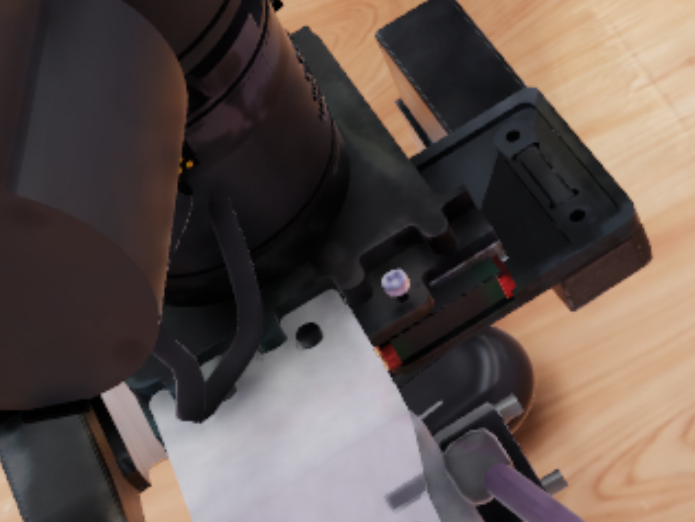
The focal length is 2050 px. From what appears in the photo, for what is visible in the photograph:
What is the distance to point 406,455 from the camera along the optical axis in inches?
14.58

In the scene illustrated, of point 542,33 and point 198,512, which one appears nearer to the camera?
point 198,512

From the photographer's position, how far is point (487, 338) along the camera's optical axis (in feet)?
1.961

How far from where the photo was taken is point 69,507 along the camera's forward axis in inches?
16.98

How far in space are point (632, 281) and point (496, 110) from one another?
7.10 inches

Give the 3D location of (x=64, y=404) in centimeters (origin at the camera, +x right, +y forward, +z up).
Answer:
(-4.7, 34.3, -2.4)

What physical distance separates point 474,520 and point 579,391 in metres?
0.233

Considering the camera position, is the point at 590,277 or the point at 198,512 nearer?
the point at 198,512

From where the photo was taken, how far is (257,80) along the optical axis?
1.290ft

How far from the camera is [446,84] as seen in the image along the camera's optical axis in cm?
47.3

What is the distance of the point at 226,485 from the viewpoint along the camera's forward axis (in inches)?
14.78

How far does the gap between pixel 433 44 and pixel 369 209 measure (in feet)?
0.246

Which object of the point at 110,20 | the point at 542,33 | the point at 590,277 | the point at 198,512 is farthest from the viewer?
the point at 542,33

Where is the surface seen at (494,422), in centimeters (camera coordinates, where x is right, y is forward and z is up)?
(2.7, 38.1, -3.0)

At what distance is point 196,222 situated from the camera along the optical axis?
1.319 ft

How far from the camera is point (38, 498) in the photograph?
437mm

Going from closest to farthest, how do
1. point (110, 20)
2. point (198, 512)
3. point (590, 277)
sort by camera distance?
point (110, 20) < point (198, 512) < point (590, 277)

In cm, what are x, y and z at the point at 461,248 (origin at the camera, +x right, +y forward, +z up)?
(2.3, 41.3, 0.2)

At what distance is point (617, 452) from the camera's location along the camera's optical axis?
1.926ft

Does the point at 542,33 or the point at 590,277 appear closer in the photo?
the point at 590,277

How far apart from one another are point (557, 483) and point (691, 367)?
0.708ft

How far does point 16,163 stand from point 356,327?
4.36 inches

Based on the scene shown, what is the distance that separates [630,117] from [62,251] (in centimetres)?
37.0
